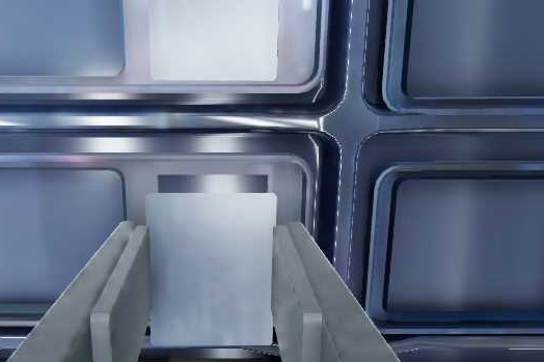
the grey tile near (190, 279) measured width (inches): 1.2
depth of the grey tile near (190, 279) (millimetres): 111
